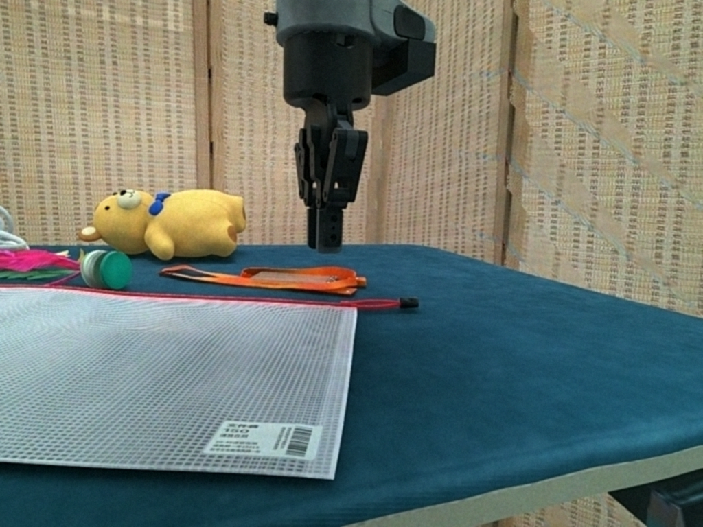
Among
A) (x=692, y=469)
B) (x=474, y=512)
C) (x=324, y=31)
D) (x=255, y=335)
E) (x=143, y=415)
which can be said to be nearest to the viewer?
(x=474, y=512)

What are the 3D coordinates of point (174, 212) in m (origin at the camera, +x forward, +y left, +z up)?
(0.609, 0.248, 0.072)

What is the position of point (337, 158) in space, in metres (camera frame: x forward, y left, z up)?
(0.325, 0.011, 0.079)

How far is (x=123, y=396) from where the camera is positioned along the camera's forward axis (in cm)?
21.4

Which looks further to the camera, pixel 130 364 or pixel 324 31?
pixel 324 31

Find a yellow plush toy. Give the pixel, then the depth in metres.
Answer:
(202, 215), 0.613 metres

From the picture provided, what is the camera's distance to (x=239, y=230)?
2.270 feet

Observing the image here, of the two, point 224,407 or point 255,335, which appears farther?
point 255,335

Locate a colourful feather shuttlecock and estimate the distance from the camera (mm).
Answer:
(116, 265), 431 mm

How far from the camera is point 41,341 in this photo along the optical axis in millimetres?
278

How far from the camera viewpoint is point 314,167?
0.356 meters

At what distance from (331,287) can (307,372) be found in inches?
8.37

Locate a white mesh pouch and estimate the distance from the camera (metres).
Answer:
(177, 398), 0.215 metres

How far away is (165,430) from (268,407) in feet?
0.155

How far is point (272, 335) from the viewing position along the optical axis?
31.2 centimetres

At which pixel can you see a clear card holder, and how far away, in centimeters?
(286, 278), 50.1 centimeters

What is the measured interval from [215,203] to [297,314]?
34.4 centimetres

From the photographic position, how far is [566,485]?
0.635ft

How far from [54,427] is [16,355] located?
0.324ft

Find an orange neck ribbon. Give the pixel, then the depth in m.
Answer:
(341, 287), 0.467 m

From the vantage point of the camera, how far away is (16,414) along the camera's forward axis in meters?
0.193

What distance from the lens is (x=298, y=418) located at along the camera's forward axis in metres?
0.202
